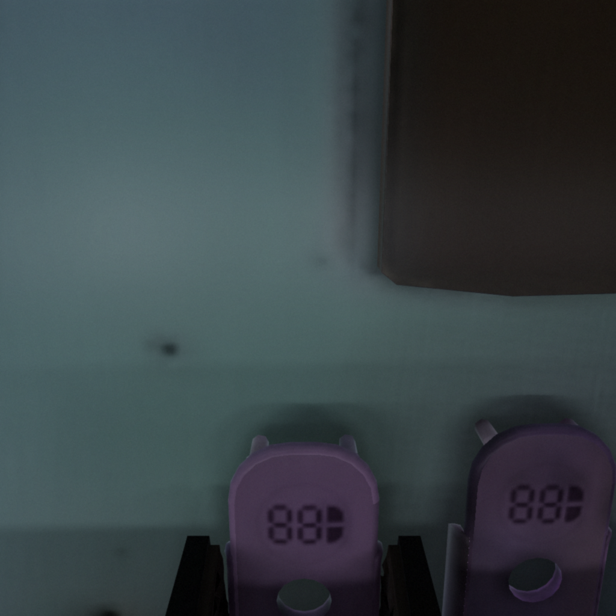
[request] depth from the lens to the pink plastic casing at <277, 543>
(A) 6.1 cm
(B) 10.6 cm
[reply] B
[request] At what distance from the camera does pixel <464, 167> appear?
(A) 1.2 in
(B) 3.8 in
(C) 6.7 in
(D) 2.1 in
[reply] B
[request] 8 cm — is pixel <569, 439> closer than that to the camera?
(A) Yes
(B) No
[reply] B
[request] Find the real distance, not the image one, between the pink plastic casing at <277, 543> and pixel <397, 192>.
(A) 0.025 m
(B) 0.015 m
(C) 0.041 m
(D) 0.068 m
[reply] D
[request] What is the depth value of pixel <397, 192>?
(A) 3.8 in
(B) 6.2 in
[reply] A
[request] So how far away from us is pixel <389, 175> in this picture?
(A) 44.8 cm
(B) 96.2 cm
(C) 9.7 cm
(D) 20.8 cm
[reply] C
